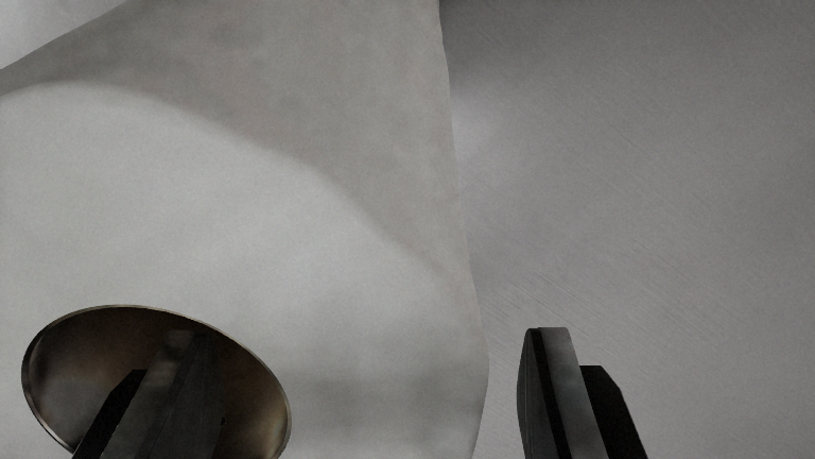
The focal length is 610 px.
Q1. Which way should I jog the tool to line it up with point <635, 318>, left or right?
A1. Right!

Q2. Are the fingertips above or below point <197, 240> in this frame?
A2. The fingertips appear below point <197, 240> in the frame.

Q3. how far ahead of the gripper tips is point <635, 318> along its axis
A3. Roughly 26.4 cm.

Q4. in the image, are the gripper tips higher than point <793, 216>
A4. No.

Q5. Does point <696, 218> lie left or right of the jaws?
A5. Should be right.

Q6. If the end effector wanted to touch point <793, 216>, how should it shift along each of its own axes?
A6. Go 26.0 cm to the right, 12.0 cm down and 26.1 cm forward.

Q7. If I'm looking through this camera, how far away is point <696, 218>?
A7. That's 40.3 cm.

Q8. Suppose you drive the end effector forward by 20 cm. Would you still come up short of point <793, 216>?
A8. yes

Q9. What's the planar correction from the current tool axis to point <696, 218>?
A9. To center point <696, 218> on the tool axis, the gripper moves 19.8 cm to the right and 12.2 cm down.

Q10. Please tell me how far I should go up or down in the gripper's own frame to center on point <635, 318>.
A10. Shift 20.7 cm down.

